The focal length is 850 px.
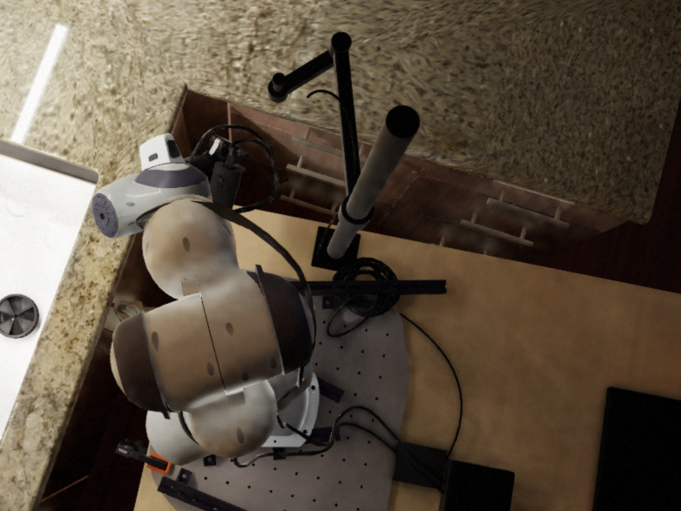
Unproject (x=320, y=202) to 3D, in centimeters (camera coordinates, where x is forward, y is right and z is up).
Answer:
(220.6, -5.2, 13.8)

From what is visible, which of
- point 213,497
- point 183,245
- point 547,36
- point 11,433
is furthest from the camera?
point 547,36

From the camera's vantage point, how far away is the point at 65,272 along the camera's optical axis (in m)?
1.469

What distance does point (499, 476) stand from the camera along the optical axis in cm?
156.0

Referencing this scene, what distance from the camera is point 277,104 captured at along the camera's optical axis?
1561 millimetres

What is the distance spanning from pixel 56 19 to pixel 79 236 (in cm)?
41.7

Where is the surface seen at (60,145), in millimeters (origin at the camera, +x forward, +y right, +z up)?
(1503, -508, 199)

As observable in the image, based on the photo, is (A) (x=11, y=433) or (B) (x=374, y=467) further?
(B) (x=374, y=467)

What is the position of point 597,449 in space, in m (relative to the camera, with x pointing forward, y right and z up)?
(1.638, 0.472, -0.358)

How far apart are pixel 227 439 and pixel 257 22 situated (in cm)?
91.9

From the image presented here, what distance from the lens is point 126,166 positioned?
151.1 cm

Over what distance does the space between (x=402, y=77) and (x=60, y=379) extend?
825 mm

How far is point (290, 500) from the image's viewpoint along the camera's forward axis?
1.556 metres

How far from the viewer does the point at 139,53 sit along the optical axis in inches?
60.91

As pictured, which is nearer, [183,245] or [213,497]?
[183,245]

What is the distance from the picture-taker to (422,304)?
164.7cm

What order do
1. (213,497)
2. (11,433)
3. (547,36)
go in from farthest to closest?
(547,36)
(213,497)
(11,433)

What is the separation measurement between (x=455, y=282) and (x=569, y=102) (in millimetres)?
396

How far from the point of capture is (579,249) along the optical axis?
8.171ft

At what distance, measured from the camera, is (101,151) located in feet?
4.954

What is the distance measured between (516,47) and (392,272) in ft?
1.588

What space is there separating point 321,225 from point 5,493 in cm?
74.4
